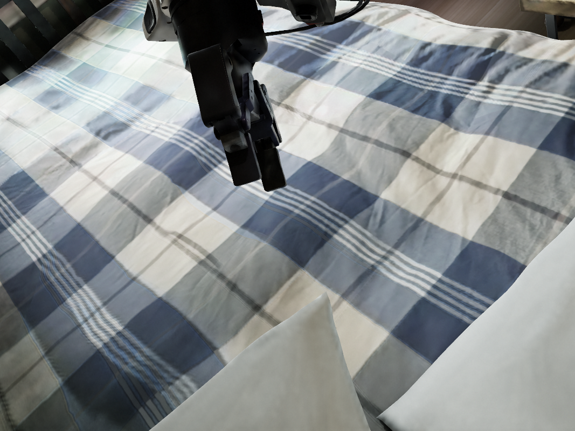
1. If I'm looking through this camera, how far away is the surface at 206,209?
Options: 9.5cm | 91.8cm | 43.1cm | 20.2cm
91.8cm
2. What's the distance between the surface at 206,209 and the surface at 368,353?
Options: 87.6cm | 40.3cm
40.3cm
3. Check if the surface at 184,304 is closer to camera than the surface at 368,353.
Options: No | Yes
No
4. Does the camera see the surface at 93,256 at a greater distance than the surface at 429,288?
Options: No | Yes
Yes
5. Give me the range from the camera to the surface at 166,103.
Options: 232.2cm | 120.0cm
120.0cm
